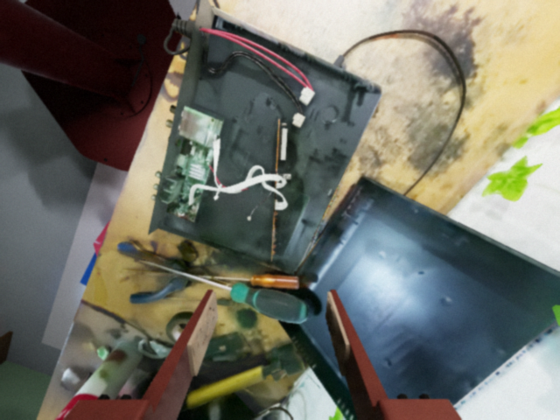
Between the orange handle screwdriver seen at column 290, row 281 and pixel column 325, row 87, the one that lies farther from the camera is the orange handle screwdriver seen at column 290, row 281.
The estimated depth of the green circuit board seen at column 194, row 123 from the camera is 0.233 meters.
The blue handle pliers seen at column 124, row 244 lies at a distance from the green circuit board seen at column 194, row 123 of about 0.215 meters.
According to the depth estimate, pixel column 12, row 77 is 0.886 meters from the camera.
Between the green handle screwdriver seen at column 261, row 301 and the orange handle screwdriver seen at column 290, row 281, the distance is 0.050 meters.
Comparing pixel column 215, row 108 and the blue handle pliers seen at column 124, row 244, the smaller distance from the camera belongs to pixel column 215, row 108.
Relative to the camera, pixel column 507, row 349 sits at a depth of 0.191 meters.
